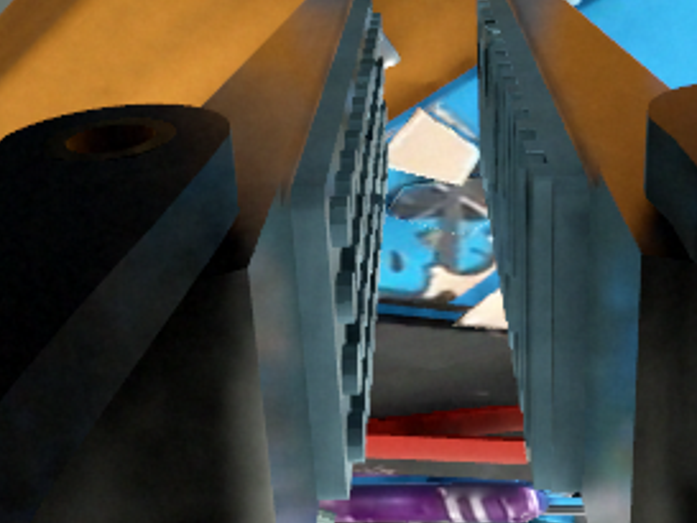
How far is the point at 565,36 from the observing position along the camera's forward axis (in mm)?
79

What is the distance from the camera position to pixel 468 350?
0.594 ft

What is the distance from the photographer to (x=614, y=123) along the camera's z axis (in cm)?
5.8

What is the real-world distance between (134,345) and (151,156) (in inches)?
0.42

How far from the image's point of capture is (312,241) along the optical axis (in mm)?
55

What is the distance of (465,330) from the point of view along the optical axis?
0.576ft

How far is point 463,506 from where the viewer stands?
9.31 inches

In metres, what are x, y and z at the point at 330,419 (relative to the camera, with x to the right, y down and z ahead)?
(-0.001, 0.010, 0.061)

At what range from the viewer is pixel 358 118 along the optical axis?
7.1 cm

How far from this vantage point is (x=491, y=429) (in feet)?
0.675

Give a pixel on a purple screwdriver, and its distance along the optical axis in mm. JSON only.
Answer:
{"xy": [517, 501], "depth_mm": 235}

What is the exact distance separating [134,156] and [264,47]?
43 millimetres

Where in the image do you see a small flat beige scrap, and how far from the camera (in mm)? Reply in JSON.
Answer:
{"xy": [430, 159], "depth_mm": 140}

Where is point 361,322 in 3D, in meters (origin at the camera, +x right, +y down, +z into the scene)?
(0.001, 0.004, 0.065)
